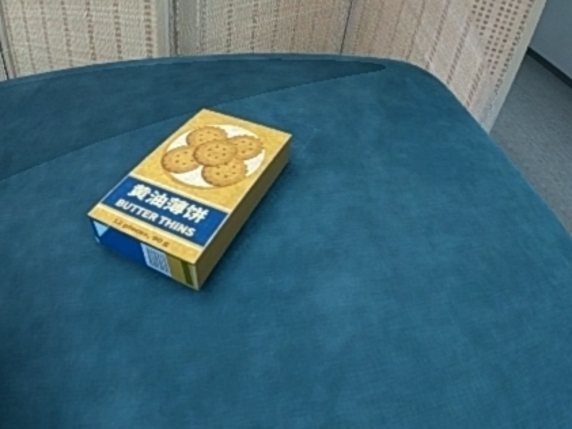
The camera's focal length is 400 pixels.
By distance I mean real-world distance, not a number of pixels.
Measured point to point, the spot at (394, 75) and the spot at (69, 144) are 41.3 cm apart.
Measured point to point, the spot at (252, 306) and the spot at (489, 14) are 98.4 cm apart.
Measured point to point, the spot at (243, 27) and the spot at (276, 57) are 18.1 cm apart.
